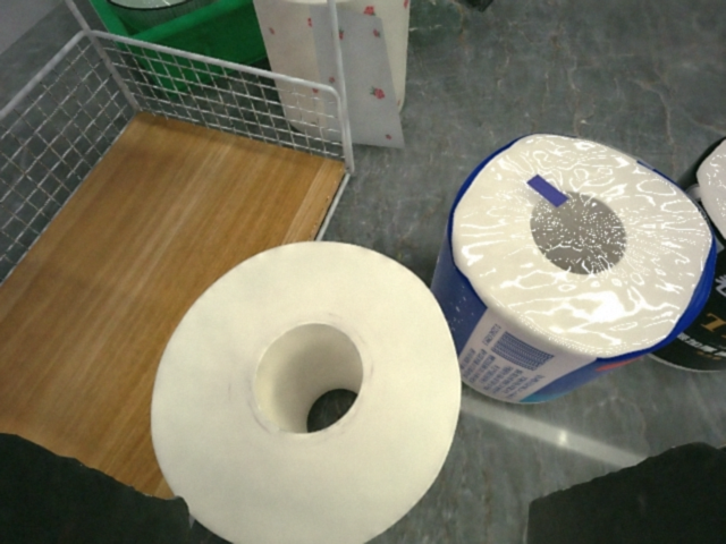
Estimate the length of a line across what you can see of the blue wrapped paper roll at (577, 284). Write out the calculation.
True size: about 10.9 cm
Edge pixels: (508, 142), (618, 367)
Size in pixels = sqrt((618 - 508)^2 + (367 - 142)^2) = 250 px
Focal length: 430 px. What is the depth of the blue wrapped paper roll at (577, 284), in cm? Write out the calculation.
Depth = focal length * true size / size in pixels = 430 * 10.9 / 250 = 18.7 cm
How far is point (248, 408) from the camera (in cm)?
14.8
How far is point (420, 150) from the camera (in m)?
0.349
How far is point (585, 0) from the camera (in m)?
0.429
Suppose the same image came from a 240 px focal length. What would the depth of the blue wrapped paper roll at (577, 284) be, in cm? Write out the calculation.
Depth = focal length * true size / size in pixels = 240 * 10.9 / 250 = 10.5 cm
